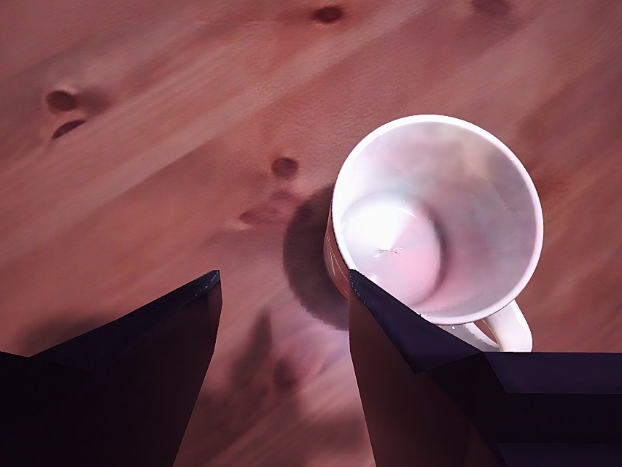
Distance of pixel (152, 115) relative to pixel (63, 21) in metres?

0.079 m

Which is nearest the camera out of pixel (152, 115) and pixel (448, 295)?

pixel (448, 295)

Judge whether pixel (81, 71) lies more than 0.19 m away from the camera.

yes

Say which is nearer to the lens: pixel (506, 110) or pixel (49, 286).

pixel (49, 286)

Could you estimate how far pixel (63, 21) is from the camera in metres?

0.257 m

